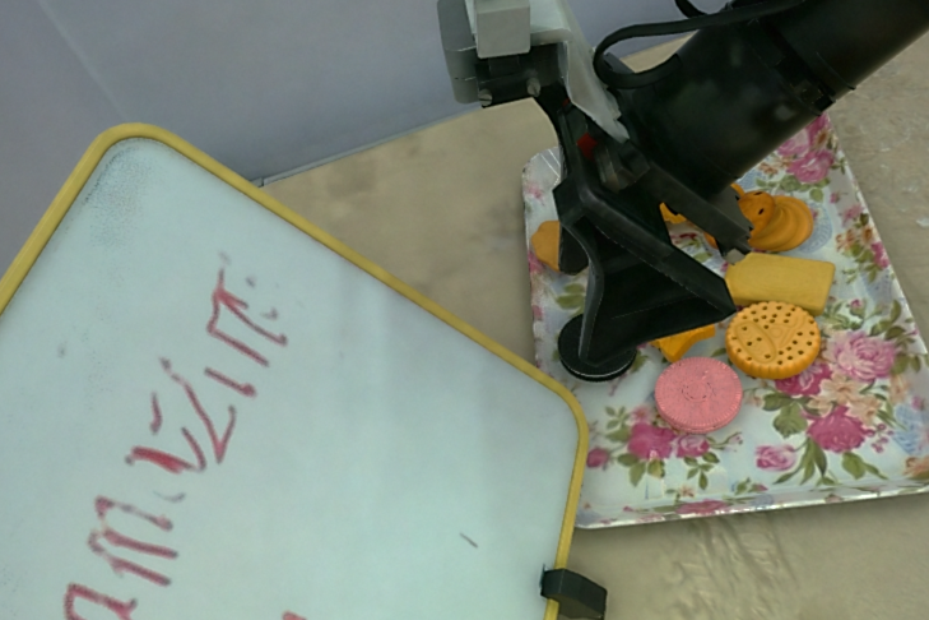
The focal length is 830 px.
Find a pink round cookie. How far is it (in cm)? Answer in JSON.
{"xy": [714, 394], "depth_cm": 44.9}
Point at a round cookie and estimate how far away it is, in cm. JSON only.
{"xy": [761, 343], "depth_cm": 45.5}
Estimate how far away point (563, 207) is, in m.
0.317
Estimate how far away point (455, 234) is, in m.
0.600
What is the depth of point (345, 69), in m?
0.695
